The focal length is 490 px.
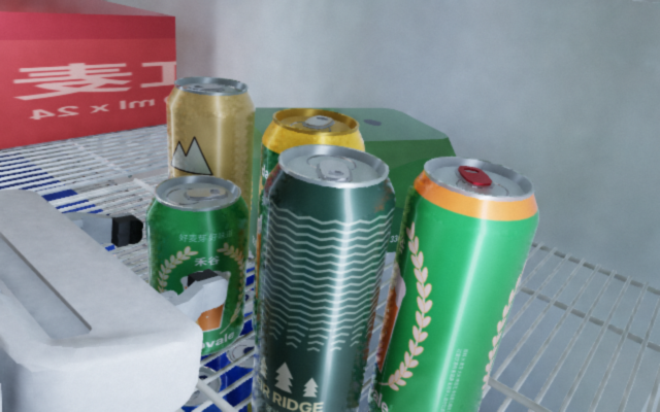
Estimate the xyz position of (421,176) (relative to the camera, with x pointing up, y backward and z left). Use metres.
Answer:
(0.015, -0.247, -0.046)

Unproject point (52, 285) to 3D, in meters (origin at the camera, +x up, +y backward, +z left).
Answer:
(-0.037, -0.229, 0.129)

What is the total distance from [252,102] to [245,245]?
0.11m

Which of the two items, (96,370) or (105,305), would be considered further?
(105,305)

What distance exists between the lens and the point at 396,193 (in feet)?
1.56

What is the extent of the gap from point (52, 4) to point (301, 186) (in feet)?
2.22

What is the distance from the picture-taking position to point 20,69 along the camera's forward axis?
23.82 inches

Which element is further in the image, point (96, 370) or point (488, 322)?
point (488, 322)

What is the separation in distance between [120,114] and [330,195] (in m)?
0.61

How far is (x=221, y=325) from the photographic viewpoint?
332mm

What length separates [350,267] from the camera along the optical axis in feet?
0.75

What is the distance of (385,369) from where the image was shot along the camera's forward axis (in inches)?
10.96

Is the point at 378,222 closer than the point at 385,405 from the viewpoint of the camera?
Yes

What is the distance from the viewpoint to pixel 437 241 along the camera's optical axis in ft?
0.76

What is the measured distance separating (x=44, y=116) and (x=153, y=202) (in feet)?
1.46

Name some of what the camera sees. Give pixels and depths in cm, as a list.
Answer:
- dark green can (350, 205): 21.7 cm
- tall green can (464, 219): 22.2 cm

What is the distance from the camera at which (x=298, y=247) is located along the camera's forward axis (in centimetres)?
22.5

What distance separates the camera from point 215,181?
341mm
